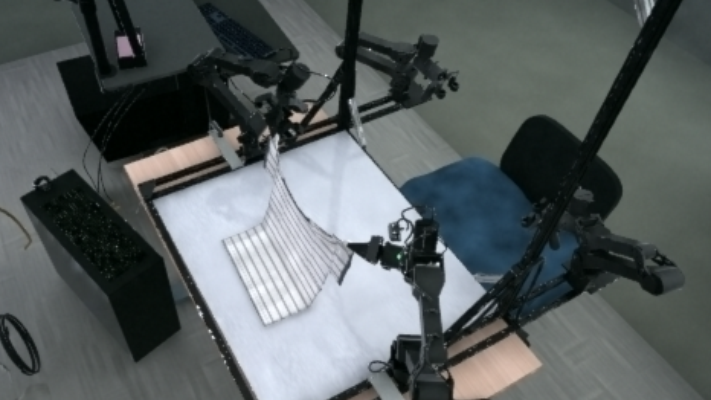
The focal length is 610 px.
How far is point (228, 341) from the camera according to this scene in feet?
5.306

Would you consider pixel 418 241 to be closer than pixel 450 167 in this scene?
Yes

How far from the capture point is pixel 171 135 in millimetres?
3109

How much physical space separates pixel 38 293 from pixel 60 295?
0.093 metres

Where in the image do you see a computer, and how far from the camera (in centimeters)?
(90, 255), 202.8 centimeters

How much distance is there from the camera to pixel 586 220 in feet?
5.681

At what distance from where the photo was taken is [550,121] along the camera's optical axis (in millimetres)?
2268

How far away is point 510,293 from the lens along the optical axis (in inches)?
64.78

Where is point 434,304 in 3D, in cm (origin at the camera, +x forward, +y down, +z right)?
(130.8, 22.3, 16.6)

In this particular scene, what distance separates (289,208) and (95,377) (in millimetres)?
1207

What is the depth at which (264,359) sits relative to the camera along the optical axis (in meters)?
1.594

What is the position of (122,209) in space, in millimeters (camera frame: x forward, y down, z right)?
(2839, 47, -1117)

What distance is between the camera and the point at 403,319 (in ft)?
5.633

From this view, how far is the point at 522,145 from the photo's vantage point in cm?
237.2

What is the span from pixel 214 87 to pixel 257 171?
0.316m

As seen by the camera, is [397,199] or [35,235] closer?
[397,199]

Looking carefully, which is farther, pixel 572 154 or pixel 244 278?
pixel 572 154

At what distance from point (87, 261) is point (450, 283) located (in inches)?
47.72
